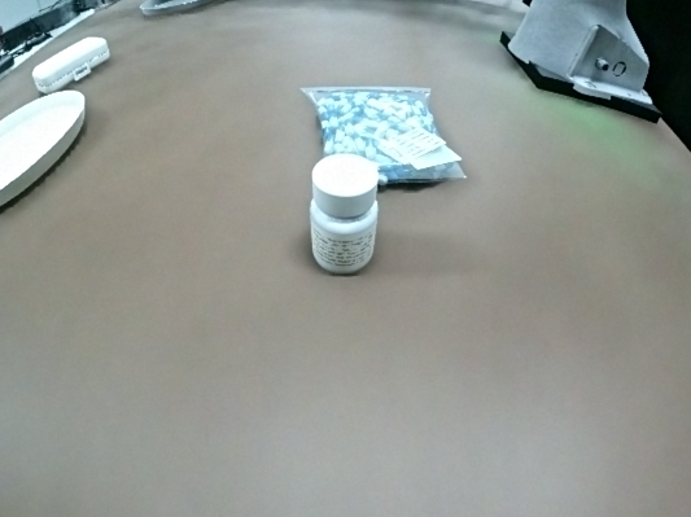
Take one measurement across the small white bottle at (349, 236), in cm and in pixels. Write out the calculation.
Real size ≈ 3.1 cm
Edge pixels: (311, 235), (374, 237)
Apparent size = √((374 − 311)² + (237 − 235)²) = 63 px
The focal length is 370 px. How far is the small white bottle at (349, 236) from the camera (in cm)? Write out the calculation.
Distance = focal length × real size ÷ apparent size = 370 × 3.1 ÷ 63 = 18.2 cm
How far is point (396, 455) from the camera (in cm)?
14.6
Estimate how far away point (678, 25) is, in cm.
35.7
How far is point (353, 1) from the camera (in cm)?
54.5
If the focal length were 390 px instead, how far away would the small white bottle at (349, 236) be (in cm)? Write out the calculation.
Distance = focal length × real size ÷ apparent size = 390 × 3.1 ÷ 63 = 19.2 cm
